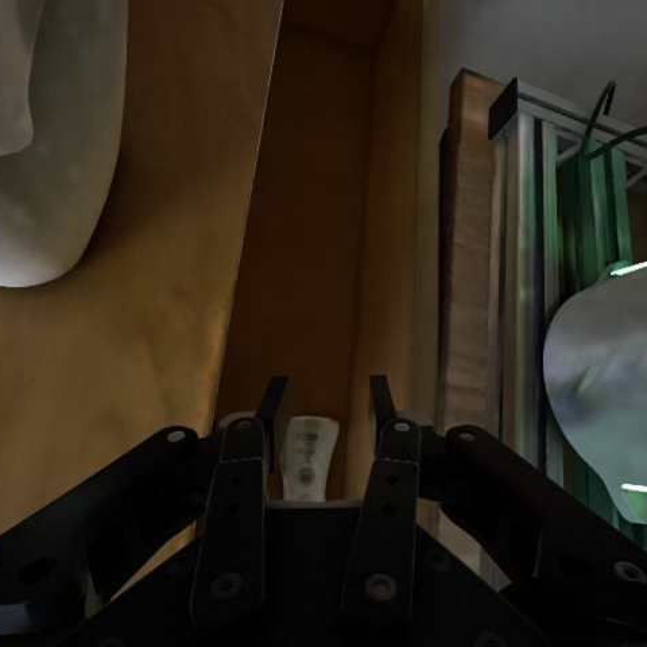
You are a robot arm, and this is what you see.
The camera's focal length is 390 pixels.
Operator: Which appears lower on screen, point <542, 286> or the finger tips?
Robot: the finger tips
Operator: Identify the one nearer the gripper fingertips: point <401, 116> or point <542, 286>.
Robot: point <542, 286>
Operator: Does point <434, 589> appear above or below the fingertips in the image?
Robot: below
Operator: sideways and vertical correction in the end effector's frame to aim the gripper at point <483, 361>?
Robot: right by 11.5 centimeters, down by 4.2 centimeters
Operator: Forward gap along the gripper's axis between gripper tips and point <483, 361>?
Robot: about 13.5 centimeters
